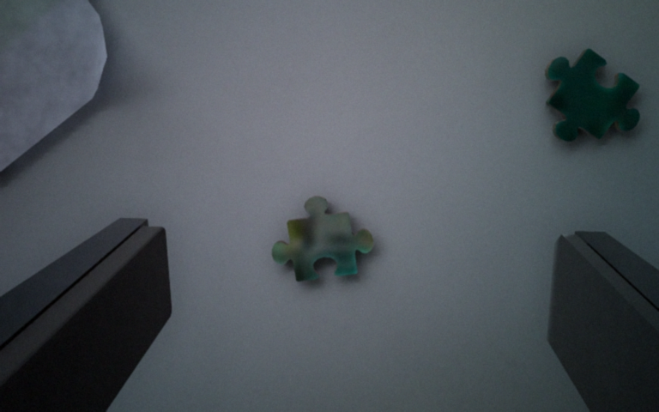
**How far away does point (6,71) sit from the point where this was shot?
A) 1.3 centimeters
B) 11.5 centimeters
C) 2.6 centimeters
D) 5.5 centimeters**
B) 11.5 centimeters

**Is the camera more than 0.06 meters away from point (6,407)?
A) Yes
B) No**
B) No

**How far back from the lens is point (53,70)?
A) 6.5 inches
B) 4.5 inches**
B) 4.5 inches

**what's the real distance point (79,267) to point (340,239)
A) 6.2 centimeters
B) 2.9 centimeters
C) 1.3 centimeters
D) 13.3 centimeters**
A) 6.2 centimeters

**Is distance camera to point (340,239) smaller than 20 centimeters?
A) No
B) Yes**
B) Yes

